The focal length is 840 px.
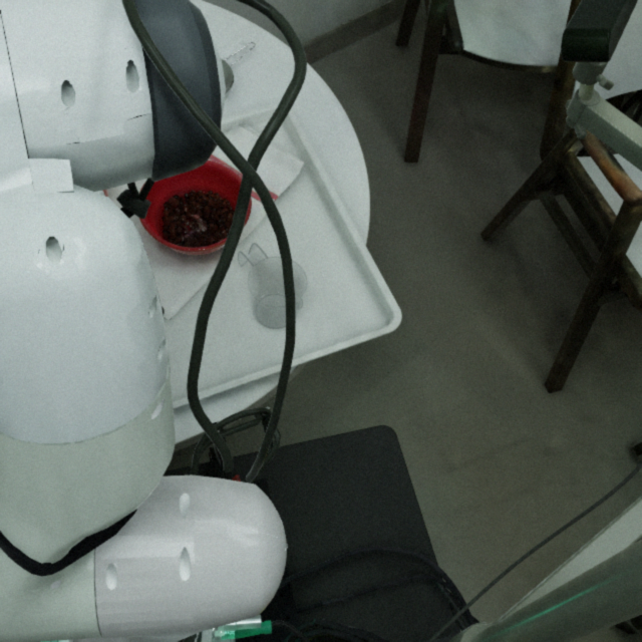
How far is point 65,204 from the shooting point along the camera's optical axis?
0.40 metres

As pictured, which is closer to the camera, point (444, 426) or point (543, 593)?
point (543, 593)

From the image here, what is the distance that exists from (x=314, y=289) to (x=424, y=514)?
2.613ft

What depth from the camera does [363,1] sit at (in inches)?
94.26

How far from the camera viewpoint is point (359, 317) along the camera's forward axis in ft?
4.01

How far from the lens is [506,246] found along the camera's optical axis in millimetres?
2205

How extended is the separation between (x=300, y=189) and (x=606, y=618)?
1.00 metres

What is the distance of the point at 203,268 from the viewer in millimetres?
1236

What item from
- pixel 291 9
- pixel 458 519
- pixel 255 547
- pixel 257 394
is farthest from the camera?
pixel 291 9

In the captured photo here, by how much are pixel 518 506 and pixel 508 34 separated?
1.10m

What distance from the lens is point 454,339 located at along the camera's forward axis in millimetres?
2057

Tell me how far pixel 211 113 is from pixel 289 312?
112mm

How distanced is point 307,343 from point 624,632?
1.05 meters

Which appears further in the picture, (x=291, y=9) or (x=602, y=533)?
(x=291, y=9)

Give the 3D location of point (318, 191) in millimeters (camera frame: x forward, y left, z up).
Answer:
(1321, 4, 203)

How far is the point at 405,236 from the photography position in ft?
7.20

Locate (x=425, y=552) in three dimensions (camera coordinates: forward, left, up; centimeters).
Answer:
(100.7, -12.5, -27.5)

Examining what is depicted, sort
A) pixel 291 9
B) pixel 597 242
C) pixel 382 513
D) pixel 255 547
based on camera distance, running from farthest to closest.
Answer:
1. pixel 291 9
2. pixel 597 242
3. pixel 382 513
4. pixel 255 547

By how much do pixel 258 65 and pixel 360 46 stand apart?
45.26 inches

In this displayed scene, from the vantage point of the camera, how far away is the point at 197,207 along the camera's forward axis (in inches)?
50.19

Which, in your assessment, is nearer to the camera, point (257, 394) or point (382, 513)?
point (382, 513)

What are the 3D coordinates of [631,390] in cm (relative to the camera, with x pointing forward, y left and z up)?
(202.8, -74.5, -16.7)

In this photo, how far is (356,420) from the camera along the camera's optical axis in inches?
76.10
